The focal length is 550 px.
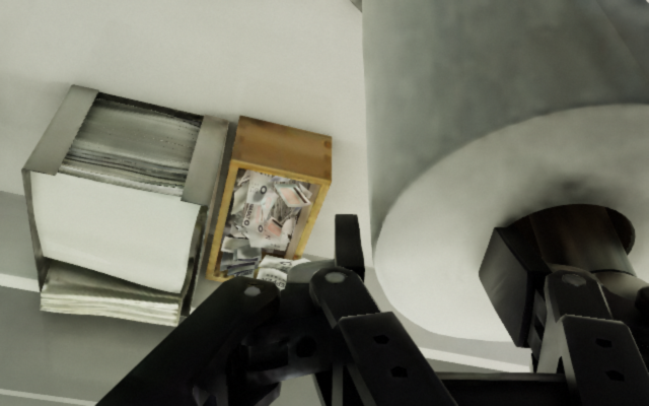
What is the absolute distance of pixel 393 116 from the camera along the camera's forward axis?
0.173 meters

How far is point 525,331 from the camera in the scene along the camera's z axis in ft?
0.452

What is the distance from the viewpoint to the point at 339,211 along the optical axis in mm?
595

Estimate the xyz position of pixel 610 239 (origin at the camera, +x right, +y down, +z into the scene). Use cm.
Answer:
(8.3, 1.0, 15.8)

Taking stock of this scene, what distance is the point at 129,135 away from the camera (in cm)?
46.2

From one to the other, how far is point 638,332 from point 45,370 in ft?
1.654

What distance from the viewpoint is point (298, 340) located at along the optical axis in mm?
120

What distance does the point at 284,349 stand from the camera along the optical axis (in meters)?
0.122

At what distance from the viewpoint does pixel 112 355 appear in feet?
1.693

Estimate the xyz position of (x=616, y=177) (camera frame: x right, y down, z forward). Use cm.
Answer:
(7.6, -0.7, 14.1)

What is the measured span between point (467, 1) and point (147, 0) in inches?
12.71

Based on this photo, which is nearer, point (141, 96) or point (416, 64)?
point (416, 64)

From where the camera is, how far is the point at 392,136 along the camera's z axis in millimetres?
168

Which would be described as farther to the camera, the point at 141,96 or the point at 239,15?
the point at 141,96

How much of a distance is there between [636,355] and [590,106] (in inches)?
2.36

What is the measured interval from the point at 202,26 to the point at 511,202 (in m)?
0.355

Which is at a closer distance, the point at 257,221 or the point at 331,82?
the point at 331,82
